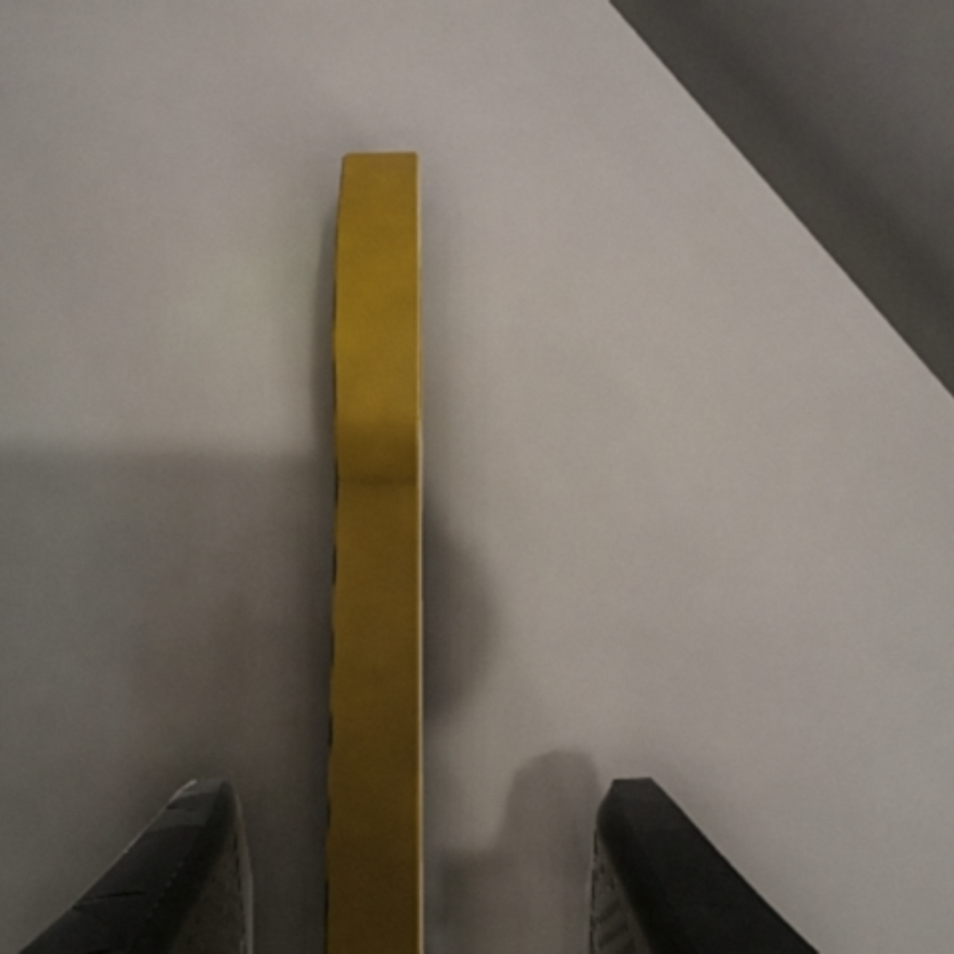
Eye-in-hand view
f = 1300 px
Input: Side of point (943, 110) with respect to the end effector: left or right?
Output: right
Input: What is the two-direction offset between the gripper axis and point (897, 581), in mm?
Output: right 51 mm, up 16 mm
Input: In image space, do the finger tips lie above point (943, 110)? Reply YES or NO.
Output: NO
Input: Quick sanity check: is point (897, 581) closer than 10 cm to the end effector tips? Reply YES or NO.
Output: YES
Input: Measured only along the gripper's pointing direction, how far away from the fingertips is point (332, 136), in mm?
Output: roughly 71 mm
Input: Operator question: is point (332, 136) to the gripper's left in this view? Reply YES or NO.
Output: YES
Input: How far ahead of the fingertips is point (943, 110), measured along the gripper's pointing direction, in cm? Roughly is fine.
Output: roughly 11 cm
